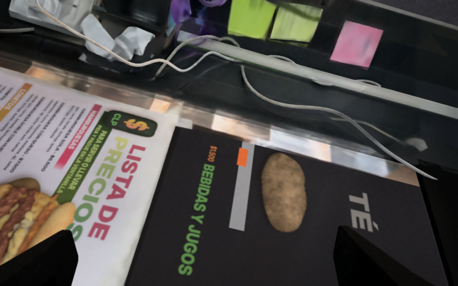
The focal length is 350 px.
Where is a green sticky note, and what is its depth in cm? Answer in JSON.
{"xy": [262, 14], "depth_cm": 59.7}
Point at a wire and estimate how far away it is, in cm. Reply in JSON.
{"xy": [270, 100], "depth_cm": 58.4}
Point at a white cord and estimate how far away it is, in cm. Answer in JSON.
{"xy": [59, 23], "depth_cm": 45.6}
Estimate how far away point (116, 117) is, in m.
0.522
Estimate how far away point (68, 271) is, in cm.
11.4
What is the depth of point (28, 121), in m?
0.482
